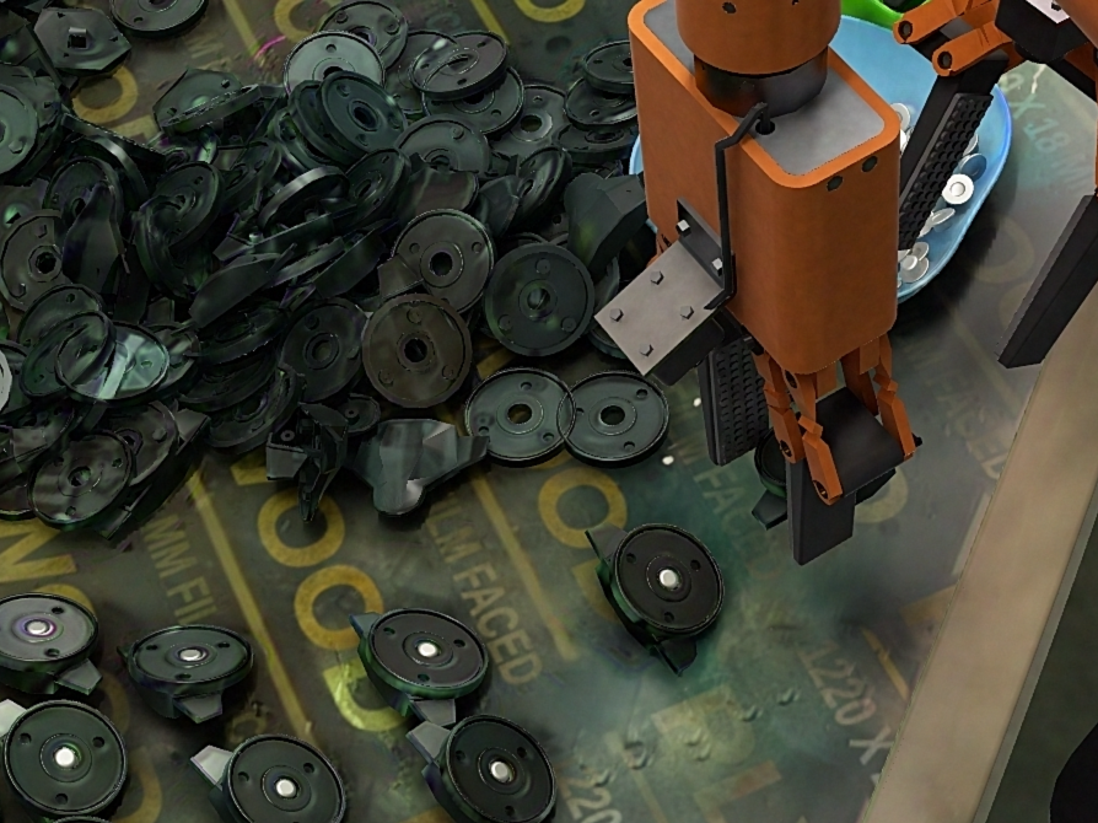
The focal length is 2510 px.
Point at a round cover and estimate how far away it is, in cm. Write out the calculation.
Pixel: (528, 394)
Opposite edges: (463, 417), (576, 417)
Span in the image = 576 - 463 = 113 px
Actual span ≈ 4.4 cm
Depth = focal length × actual span / span in the image = 2510 × 4.4 / 113 = 97.7 cm
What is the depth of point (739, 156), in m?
0.668
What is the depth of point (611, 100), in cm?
104.4
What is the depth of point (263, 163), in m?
1.007
